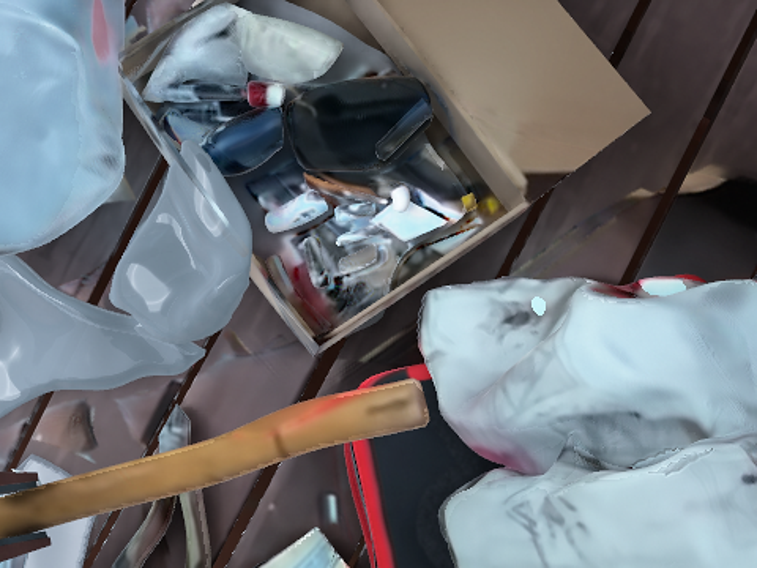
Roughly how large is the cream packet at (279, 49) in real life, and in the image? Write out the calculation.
Real size ≈ 5.7 cm
Edge pixels: (241, 40), (332, 63)
Size in pixels = √((332 - 241)² + (63 - 40)²) = 94 px
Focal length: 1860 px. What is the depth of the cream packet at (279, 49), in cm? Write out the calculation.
Distance = focal length × real size / size in pixels = 1860 × 5.7 / 94 = 112.8 cm
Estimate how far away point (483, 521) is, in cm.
100.2
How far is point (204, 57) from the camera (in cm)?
109.6
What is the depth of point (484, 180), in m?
1.15
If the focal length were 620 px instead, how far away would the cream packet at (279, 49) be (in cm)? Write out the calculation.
Distance = focal length × real size / size in pixels = 620 × 5.7 / 94 = 37.6 cm
